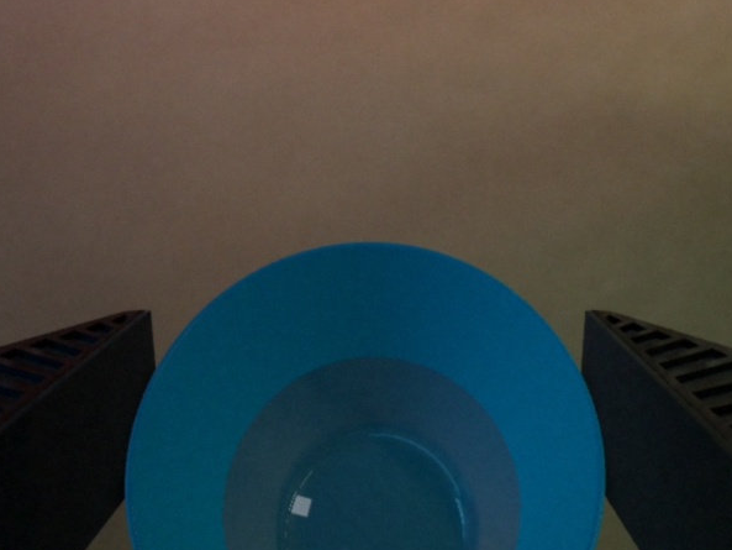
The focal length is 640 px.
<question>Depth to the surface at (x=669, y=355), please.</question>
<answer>9.1 cm.</answer>
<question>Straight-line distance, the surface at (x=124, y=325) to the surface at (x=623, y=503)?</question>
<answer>8.4 cm.</answer>
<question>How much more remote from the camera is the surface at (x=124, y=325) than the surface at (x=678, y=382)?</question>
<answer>2.5 cm.</answer>
